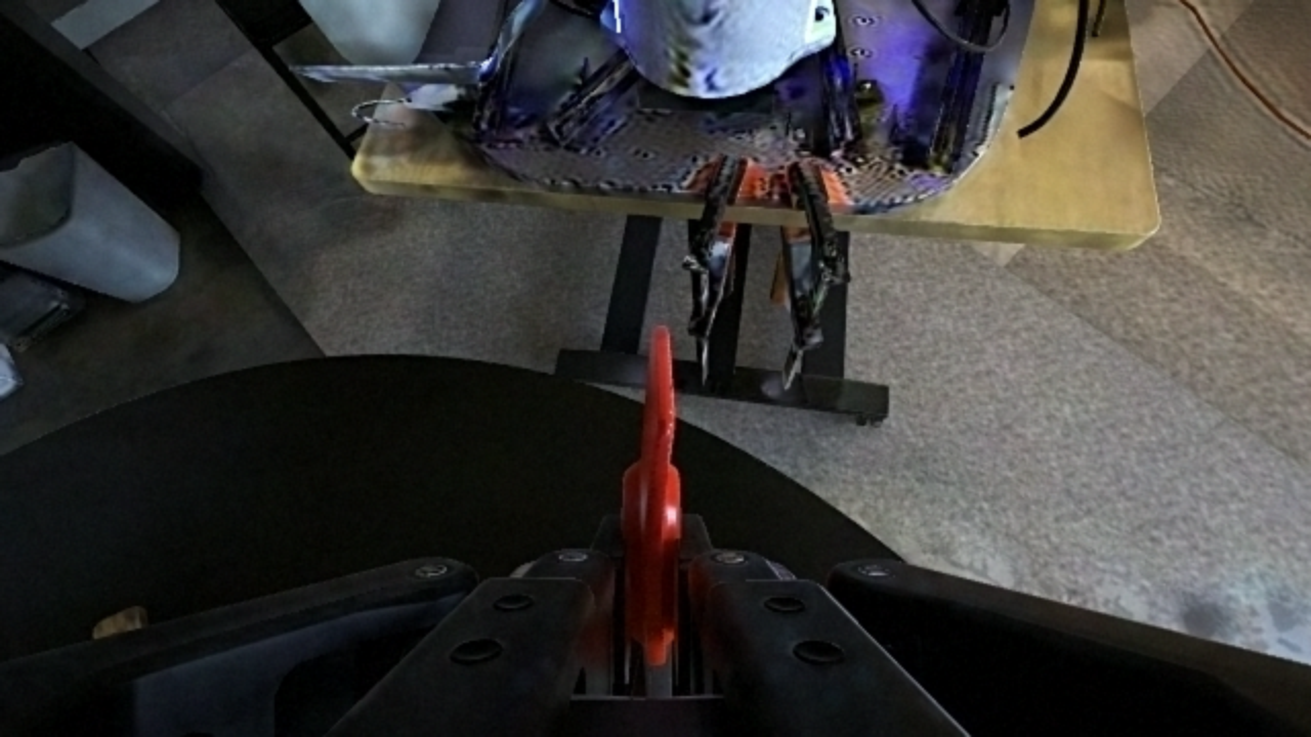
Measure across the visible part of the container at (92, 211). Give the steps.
Real size: about 27.9 cm
Edge pixels: (69, 282), (106, 170)
Size in pixels = sqrt((106 - 69)^2 + (282 - 170)^2) = 118 px
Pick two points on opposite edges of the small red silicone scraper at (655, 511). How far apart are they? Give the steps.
Real size: about 1.0 cm
Edge pixels: (622, 511), (679, 511)
Size in pixels = 679 - 622 = 57 px
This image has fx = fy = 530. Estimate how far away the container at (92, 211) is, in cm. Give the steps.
Depth = focal length * real size / size in pixels = 530 * 27.9 / 118 = 125.3 cm
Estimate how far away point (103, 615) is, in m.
0.33
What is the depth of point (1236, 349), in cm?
105.3
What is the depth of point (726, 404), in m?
1.12
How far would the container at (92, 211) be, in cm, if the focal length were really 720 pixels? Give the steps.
Depth = focal length * real size / size in pixels = 720 * 27.9 / 118 = 170.2 cm
